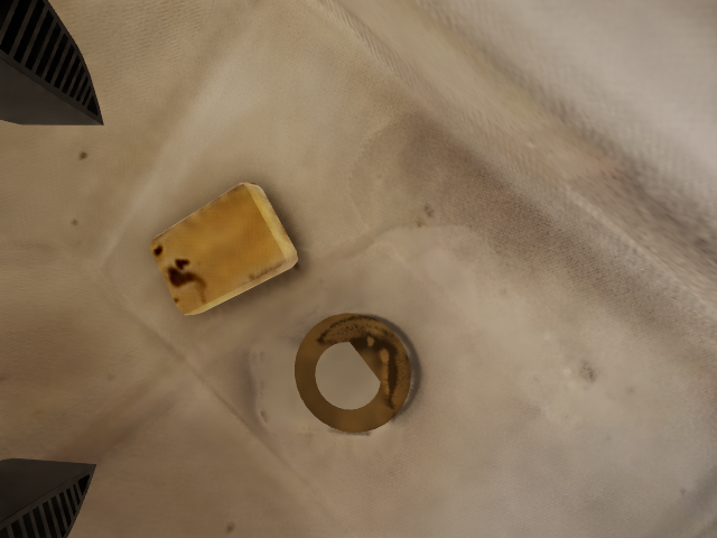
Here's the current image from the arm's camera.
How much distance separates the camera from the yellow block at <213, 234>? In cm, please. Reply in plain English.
The yellow block at <213, 234> lies at roughly 35.6 cm from the camera.
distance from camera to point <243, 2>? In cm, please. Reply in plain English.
Along the camera's viewing axis, point <243, 2> is 37.0 cm out.
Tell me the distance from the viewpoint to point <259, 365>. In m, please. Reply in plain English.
From the viewpoint of this photo, point <259, 365> is 0.388 m away.
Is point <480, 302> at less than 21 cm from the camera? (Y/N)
N.
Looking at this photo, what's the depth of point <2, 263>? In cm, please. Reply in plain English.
Point <2, 263> is at a depth of 37.0 cm.
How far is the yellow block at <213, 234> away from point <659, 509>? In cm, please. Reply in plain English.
The distance separating the yellow block at <213, 234> and point <659, 509> is roughly 29.1 cm.
